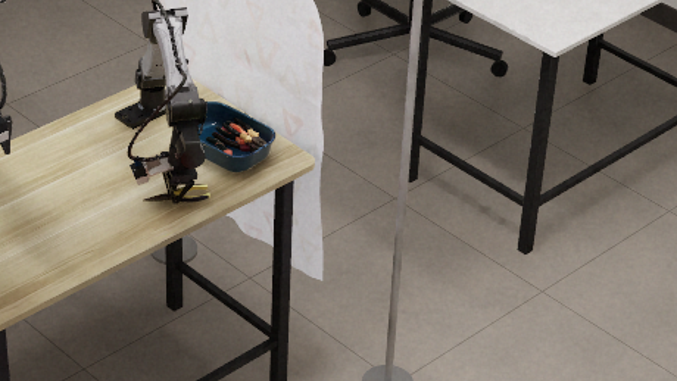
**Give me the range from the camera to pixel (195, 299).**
approx. 5.07 metres

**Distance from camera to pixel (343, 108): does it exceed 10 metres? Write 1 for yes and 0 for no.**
0

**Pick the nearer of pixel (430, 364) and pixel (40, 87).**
pixel (430, 364)

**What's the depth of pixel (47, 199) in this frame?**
approx. 4.18 metres

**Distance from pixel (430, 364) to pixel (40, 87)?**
approx. 1.82 metres

